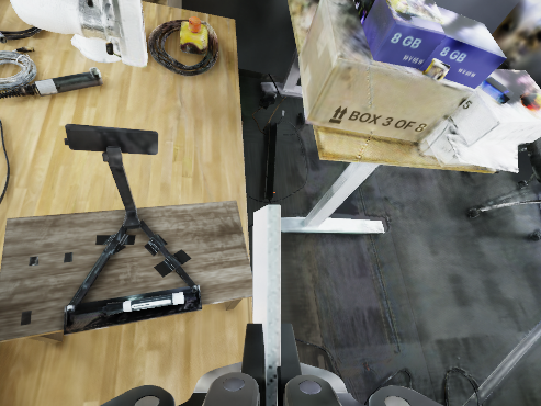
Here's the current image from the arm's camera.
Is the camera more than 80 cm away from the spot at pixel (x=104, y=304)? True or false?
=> False.
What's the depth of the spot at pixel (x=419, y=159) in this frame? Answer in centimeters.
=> 110.5 cm.
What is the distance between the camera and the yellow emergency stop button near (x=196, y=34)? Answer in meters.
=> 1.078 m.
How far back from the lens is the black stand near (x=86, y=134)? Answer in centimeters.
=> 39.1 cm.
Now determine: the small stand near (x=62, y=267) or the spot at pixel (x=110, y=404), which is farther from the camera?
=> The small stand near (x=62, y=267).
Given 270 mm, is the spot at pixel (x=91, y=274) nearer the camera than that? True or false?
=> False.
